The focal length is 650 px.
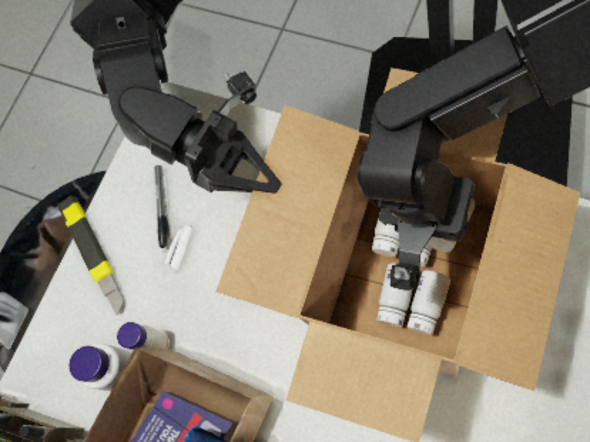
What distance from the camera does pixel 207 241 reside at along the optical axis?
96.1 cm

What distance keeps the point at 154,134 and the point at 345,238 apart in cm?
27.3

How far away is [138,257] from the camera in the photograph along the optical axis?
0.979 meters

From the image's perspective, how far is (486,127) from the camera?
748mm

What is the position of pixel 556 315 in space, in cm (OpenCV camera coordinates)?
(33.8, 12.3, 80.7)

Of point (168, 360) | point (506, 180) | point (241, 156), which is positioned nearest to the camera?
point (506, 180)

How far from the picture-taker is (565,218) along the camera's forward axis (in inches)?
28.63

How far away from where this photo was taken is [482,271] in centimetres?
69.8

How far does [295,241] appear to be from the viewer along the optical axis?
0.752 metres

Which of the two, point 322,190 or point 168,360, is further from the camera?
point 168,360

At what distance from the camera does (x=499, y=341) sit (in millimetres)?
685

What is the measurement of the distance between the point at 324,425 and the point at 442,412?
6.06 inches

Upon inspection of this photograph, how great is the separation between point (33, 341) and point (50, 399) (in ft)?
0.301

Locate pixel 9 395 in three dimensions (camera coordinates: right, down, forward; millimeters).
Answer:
(-404, 249, 956)

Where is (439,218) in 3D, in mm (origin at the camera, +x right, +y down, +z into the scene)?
(155, -2, 682)

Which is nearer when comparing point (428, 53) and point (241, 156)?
point (241, 156)

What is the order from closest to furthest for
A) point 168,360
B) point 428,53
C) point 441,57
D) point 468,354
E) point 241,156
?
point 468,354
point 241,156
point 168,360
point 441,57
point 428,53

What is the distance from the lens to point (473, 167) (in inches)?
30.10

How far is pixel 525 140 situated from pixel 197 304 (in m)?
1.222

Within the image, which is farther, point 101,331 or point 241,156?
point 101,331

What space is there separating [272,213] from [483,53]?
0.298 m

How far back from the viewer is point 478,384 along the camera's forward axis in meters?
0.804

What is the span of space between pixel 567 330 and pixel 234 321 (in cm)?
44.8
